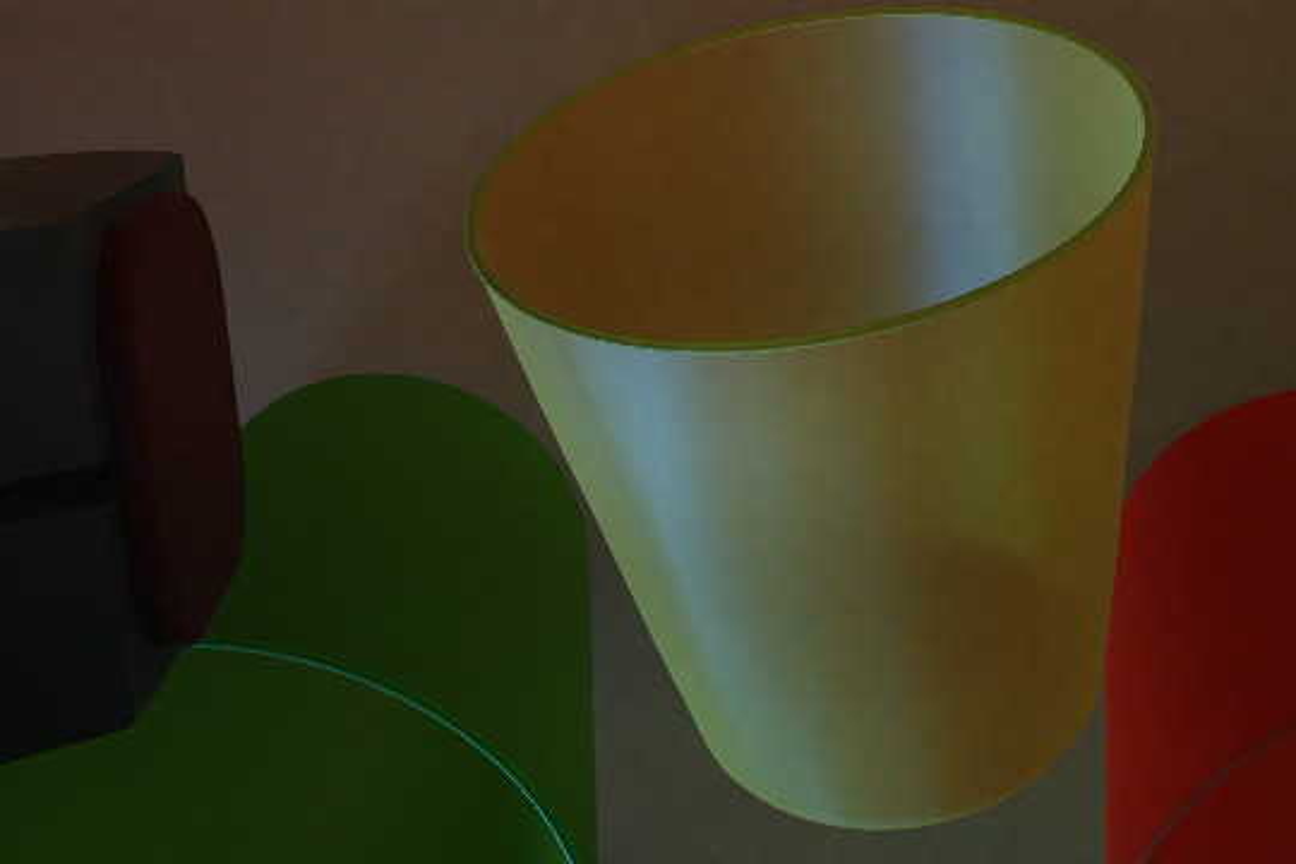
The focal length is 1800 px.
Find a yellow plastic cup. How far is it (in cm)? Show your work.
Location: (807, 294)
Edge pixels: (757, 796), (825, 12)
Apparent size = √((825 - 757)² + (796 - 12)²) = 787 px
Actual size ≈ 10.1 cm
Distance = focal length × actual size / apparent size = 1800 × 10.1 / 787 = 23.1 cm
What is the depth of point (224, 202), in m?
0.249
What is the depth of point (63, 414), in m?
0.114
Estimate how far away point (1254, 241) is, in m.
0.247
